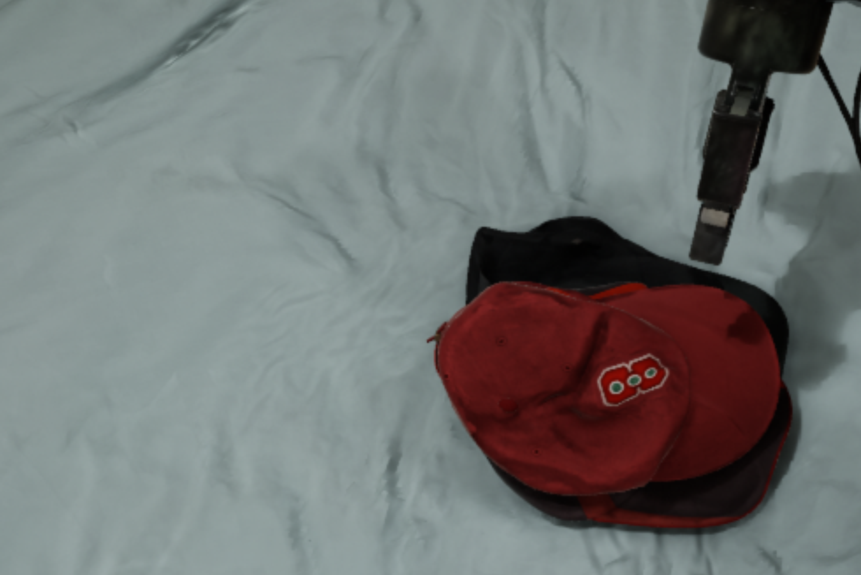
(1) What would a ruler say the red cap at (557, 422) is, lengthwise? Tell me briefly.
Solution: around 24.9 cm
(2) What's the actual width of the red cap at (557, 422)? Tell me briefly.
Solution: 15.2 cm, roughly.
